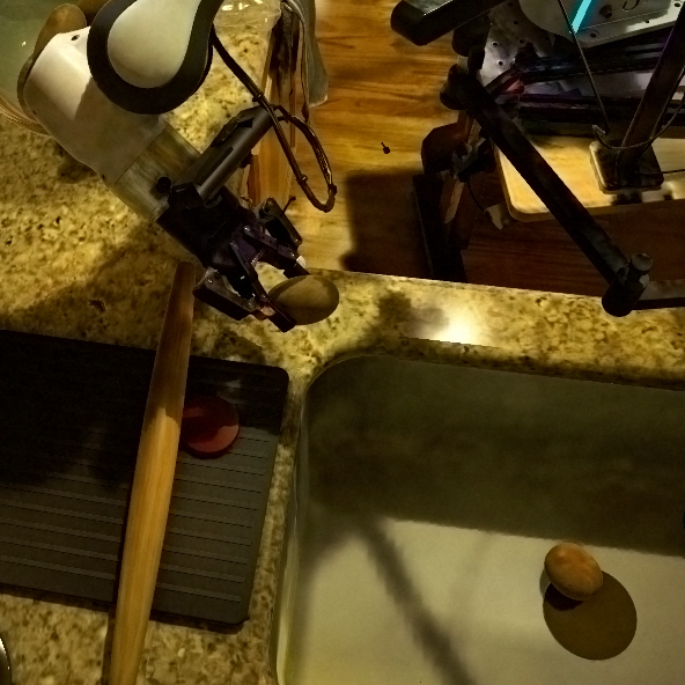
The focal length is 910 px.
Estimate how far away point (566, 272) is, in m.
2.121
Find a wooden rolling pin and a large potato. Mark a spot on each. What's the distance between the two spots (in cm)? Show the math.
Wooden rolling pin: at (155, 473), depth ~ 91.9 cm
Large potato: at (296, 293), depth ~ 90.3 cm
Difference in the image plane ~ 23.0 cm
Depth difference = 91.9 - 90.3 = 1.6 cm
Total distance = sqrt(difference in the image plane**2 + depth difference**2) = sqrt(23.0**2 + 1.6**2) = 23.1 cm
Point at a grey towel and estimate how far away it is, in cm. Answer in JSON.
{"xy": [312, 76], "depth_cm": 161.1}
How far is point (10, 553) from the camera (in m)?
0.931
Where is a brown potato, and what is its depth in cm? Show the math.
Position in the image: (566, 574)
Edges: (556, 588), (590, 554)
Span in the image = sqrt((590 - 556)**2 + (588 - 554)**2) = 48 px
Physical span ~ 5.8 cm
Depth = focal length * physical span / span in the image = 910 * 5.8 / 48 = 110.0 cm
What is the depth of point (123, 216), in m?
1.142
